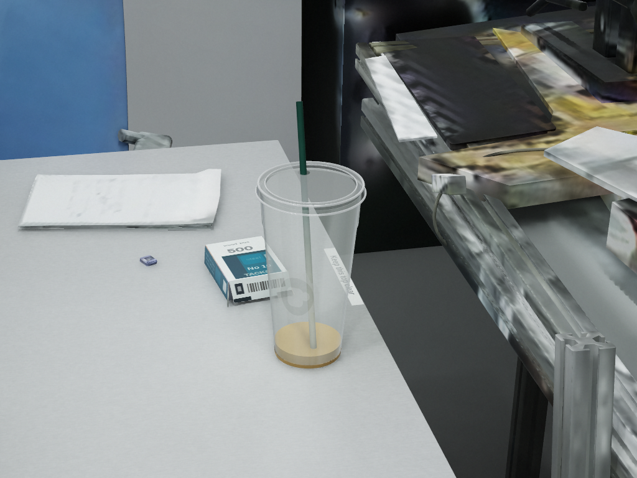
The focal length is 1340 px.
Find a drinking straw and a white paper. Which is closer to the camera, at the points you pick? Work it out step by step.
Drinking straw: at (299, 112), depth ≈ 118.7 cm
White paper: at (56, 192), depth ≈ 153.0 cm
Depths: 118.7 < 153.0
Answer: drinking straw
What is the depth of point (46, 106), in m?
1.838
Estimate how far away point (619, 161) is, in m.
1.420
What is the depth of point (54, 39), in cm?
182.5
